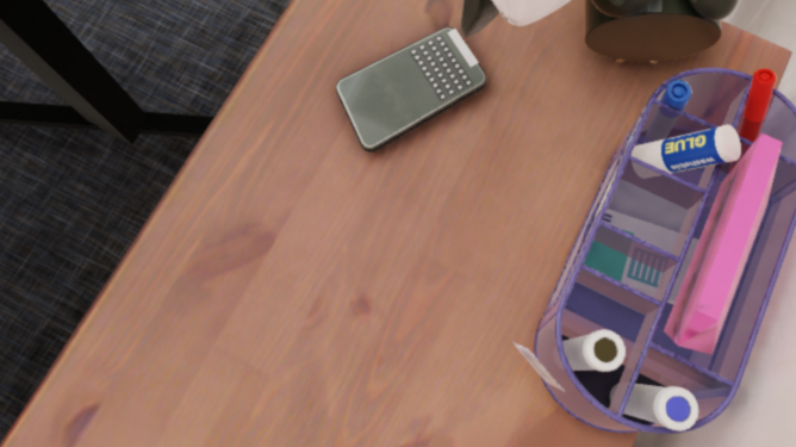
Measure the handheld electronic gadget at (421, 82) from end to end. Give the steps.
Physical span ≈ 10.3 cm
Endpoints: (349, 119), (474, 56)
Apparent span = √((474 − 349)² + (119 − 56)²) = 140 px
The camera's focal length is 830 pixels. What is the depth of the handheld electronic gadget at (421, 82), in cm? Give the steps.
Depth = focal length × physical span / apparent span = 830 × 10.3 / 140 = 61.1 cm
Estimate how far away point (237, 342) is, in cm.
55.5
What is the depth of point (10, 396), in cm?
124.8
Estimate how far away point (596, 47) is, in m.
0.598
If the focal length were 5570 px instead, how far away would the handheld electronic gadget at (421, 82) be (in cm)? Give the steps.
Depth = focal length × physical span / apparent span = 5570 × 10.3 / 140 = 409.8 cm
